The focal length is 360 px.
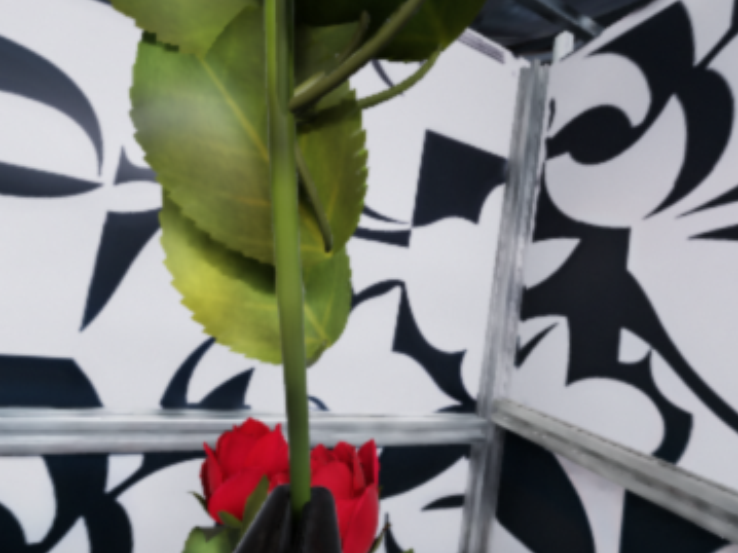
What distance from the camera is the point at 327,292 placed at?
97mm

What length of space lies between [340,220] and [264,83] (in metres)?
0.03

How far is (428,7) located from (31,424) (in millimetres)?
405

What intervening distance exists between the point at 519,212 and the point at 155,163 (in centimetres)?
51.2

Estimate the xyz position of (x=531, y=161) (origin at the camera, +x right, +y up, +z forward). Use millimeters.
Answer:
(232, 166, 524)

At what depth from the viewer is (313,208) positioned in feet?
0.23

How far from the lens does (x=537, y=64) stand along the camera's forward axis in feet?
1.71

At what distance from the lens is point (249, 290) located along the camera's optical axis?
8.5 centimetres

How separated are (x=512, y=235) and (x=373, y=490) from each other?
412 millimetres

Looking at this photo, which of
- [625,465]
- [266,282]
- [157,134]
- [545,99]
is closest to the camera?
[157,134]

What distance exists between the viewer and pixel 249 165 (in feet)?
0.22

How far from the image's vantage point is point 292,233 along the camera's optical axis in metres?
0.07

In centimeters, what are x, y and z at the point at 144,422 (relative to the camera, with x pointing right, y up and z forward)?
(-20.5, -13.3, 32.4)

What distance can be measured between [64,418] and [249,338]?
0.34 metres

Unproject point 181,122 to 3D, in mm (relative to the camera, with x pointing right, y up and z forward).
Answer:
(-34, 28, 64)

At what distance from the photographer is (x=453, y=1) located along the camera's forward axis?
71 mm

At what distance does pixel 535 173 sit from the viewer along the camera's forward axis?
520 millimetres

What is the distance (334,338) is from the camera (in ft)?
0.32

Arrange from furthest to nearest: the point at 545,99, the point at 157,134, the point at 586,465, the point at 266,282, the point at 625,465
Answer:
the point at 545,99 → the point at 586,465 → the point at 625,465 → the point at 266,282 → the point at 157,134

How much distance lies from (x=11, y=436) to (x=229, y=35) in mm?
396

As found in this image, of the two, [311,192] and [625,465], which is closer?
[311,192]

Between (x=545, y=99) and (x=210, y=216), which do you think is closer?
(x=210, y=216)
